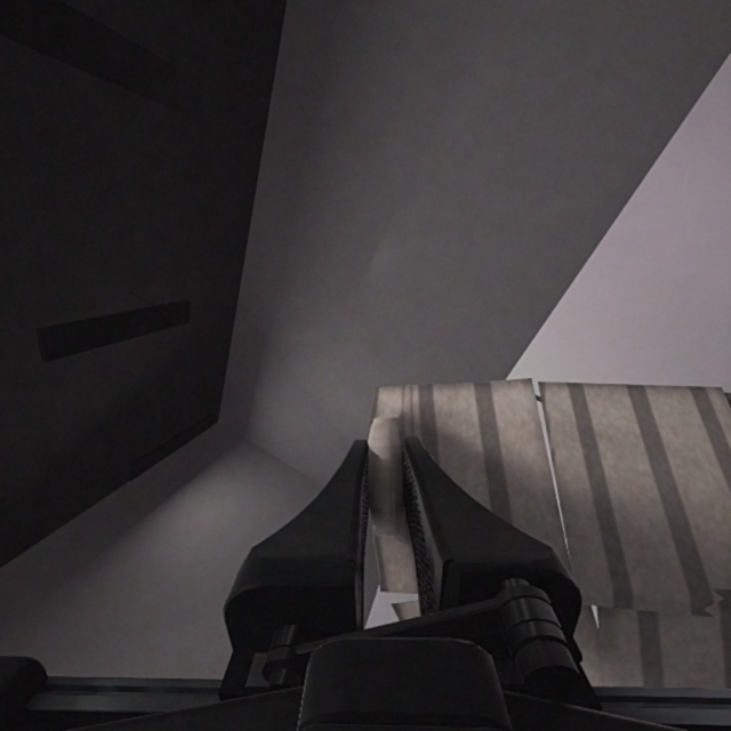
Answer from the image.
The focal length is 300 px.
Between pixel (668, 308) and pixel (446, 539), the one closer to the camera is pixel (446, 539).
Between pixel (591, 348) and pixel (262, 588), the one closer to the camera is pixel (262, 588).
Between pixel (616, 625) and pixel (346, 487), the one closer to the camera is pixel (346, 487).
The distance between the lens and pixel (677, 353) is 36 cm.
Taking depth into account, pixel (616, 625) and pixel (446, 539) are 11 cm apart.
